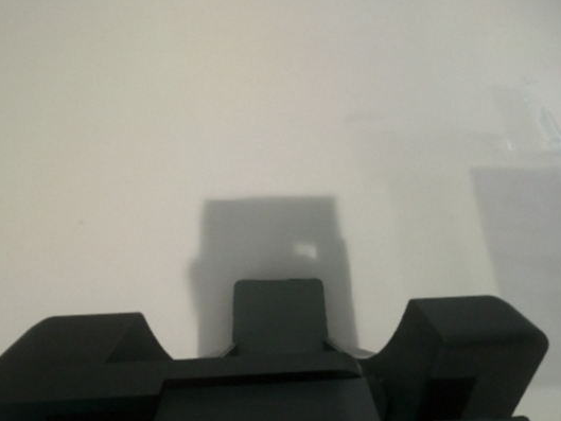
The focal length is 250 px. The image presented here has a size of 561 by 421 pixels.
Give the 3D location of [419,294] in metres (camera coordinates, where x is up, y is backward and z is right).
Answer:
(-0.057, -0.169, 0.094)

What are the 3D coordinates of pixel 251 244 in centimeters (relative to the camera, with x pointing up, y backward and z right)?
(-2.4, -18.0, -2.0)

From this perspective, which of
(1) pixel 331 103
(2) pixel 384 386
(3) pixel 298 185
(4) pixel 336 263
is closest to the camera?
(2) pixel 384 386

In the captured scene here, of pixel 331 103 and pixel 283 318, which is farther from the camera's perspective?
pixel 331 103

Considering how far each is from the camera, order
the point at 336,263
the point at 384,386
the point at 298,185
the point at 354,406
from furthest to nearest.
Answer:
the point at 298,185 > the point at 336,263 > the point at 384,386 > the point at 354,406

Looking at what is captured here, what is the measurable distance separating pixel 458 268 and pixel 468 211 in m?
0.046

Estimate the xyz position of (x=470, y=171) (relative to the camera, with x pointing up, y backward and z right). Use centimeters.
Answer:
(3.2, -20.1, 15.4)

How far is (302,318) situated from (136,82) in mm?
242

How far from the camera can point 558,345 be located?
15.9 cm

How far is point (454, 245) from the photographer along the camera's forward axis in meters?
0.181

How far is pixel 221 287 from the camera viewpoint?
170 millimetres

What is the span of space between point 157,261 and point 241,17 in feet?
0.825

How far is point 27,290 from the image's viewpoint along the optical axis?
0.556 ft

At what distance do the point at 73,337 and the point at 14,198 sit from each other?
0.718 ft

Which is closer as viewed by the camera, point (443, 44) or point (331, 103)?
point (331, 103)

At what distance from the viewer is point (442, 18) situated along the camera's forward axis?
263mm

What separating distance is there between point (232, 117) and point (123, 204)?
11.0cm

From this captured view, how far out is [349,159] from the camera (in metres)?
0.204

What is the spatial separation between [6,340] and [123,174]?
12.4cm

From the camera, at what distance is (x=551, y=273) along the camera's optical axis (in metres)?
0.174

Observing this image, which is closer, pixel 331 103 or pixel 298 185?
pixel 298 185

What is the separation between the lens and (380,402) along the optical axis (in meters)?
0.065

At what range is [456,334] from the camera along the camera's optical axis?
4.2 cm
